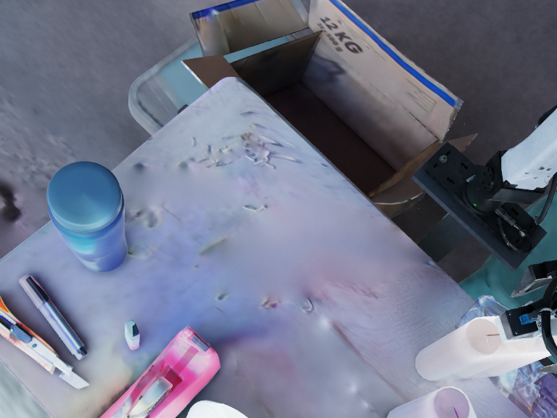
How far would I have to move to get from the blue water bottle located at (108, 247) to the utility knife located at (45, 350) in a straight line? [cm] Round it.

18 cm

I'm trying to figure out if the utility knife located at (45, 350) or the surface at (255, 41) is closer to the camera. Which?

the utility knife located at (45, 350)

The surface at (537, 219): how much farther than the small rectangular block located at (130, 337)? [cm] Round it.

21 cm

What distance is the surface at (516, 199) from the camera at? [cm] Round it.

114 cm

